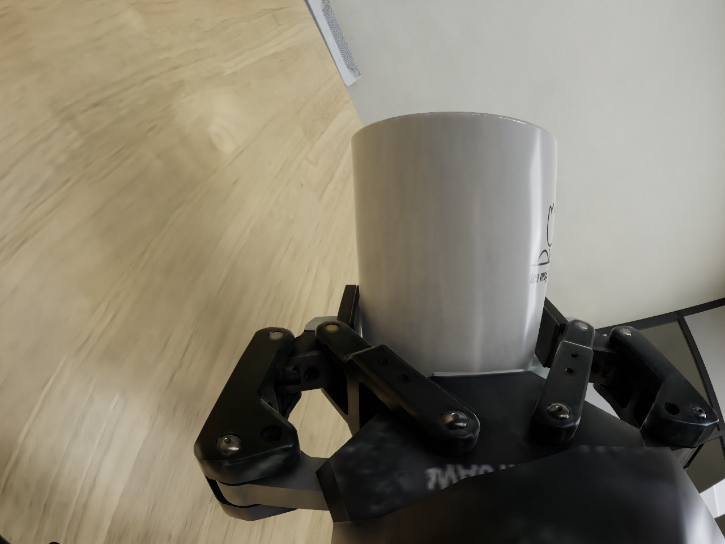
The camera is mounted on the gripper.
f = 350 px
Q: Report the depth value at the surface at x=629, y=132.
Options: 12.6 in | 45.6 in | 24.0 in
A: 45.6 in
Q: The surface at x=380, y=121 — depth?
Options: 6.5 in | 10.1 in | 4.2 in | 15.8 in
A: 4.2 in
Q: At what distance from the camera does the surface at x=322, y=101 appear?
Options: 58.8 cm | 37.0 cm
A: 37.0 cm
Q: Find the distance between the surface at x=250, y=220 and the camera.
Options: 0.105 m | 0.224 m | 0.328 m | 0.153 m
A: 0.224 m
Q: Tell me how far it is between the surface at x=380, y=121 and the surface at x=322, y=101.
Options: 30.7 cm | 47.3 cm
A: 30.7 cm
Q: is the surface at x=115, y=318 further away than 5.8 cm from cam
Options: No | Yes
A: Yes
